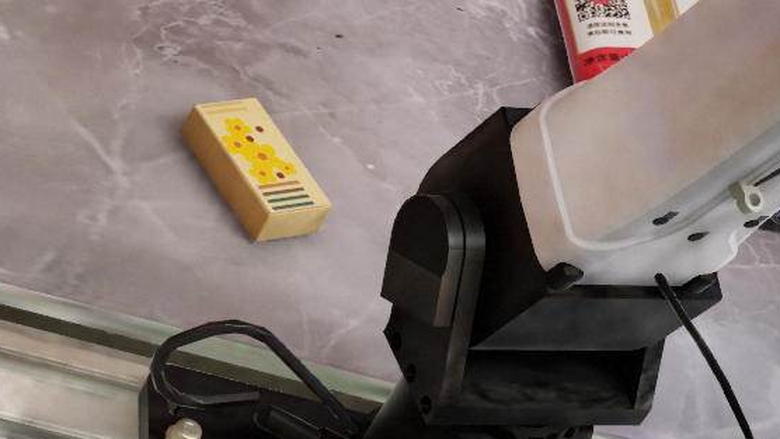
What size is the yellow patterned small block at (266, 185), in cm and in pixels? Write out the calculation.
True size ~ 6.0 cm
Edges: (208, 102), (301, 234)
Size in pixels = sqrt((301 - 208)**2 + (234 - 102)**2) = 161 px
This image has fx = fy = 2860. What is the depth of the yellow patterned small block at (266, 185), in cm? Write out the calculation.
Distance from the camera = focal length * true size / size in pixels = 2860 * 6.0 / 161 = 106.6 cm
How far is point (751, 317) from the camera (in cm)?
111.7
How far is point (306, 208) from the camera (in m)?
1.028
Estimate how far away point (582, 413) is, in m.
0.907
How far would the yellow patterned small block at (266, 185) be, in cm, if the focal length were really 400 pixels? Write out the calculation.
Distance from the camera = focal length * true size / size in pixels = 400 * 6.0 / 161 = 14.9 cm
